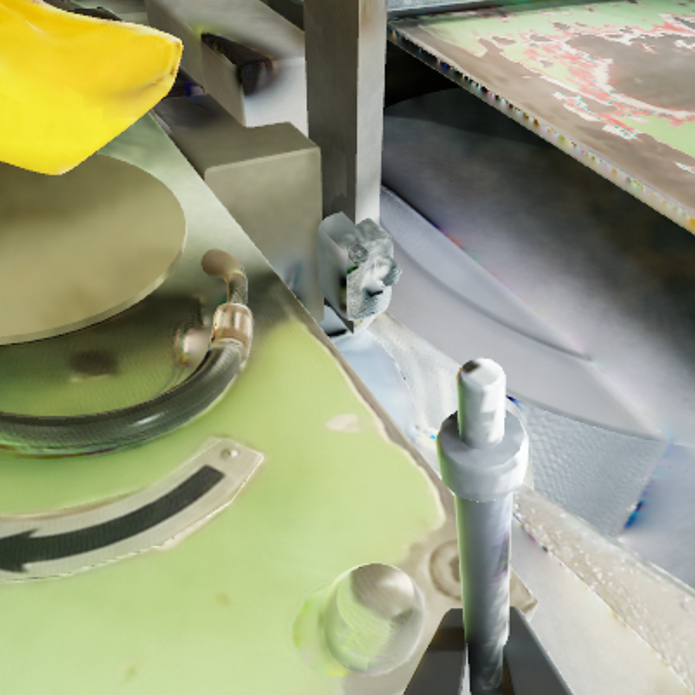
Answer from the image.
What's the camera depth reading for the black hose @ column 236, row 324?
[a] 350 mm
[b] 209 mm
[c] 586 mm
b
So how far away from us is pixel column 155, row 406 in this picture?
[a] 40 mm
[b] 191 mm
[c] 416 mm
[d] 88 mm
b
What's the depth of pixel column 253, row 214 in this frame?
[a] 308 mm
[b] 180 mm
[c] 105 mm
a
